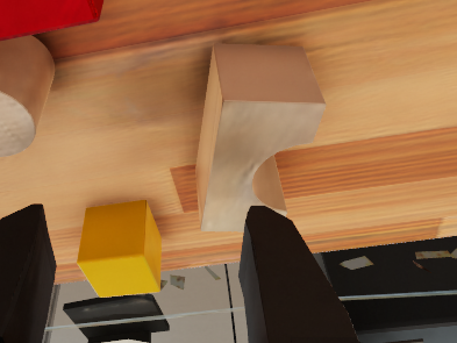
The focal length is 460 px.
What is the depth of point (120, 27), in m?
0.145
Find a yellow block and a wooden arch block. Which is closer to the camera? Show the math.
Yellow block: at (114, 237), depth ≈ 19.0 cm
Wooden arch block: at (258, 97), depth ≈ 12.8 cm
Depths: 12.8 < 19.0
Closer: wooden arch block
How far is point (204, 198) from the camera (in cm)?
16.0
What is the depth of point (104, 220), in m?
0.198
